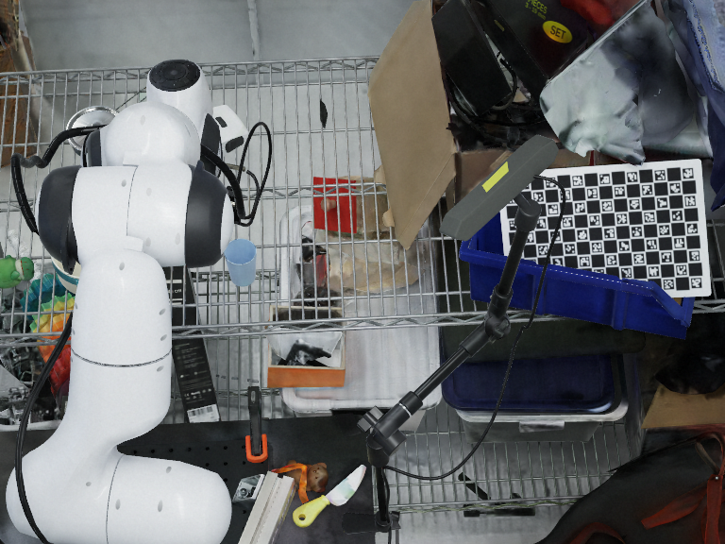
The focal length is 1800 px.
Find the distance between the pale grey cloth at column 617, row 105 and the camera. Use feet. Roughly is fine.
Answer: 8 ft.
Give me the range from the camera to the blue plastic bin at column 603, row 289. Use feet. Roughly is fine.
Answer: 9 ft.
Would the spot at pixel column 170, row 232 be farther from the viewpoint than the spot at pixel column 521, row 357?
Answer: No.
